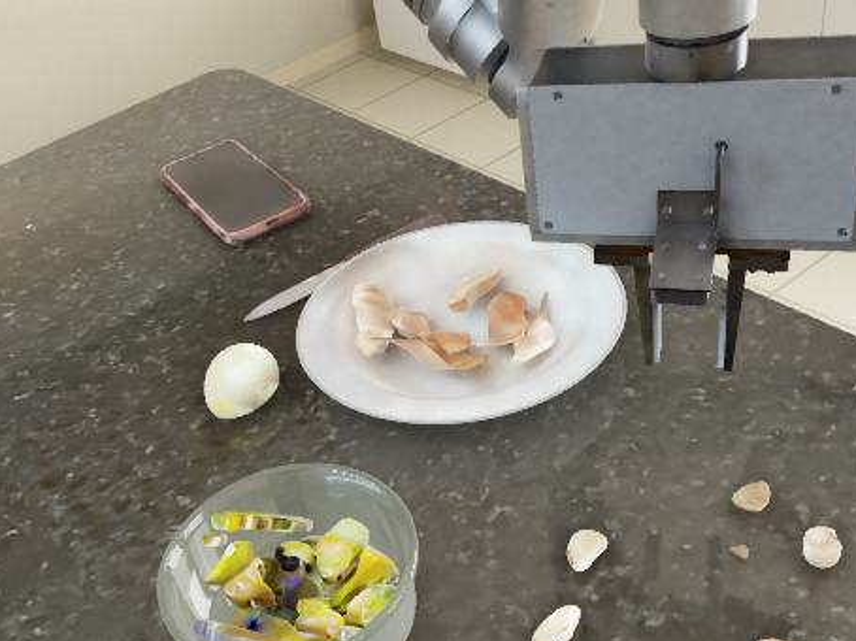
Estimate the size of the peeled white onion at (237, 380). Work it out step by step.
Actual size ≈ 5.1 cm
Edge pixels: (205, 380), (278, 380)
Apparent size = 278 − 205 = 73 px
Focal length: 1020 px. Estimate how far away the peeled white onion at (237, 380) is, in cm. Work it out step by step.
Depth = focal length × actual size / apparent size = 1020 × 5.1 / 73 = 71.3 cm
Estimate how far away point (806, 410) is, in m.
0.610
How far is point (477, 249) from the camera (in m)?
0.759
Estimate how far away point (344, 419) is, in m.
0.680
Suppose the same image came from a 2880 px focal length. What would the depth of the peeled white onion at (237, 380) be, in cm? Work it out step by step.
Depth = focal length × actual size / apparent size = 2880 × 5.1 / 73 = 201.2 cm
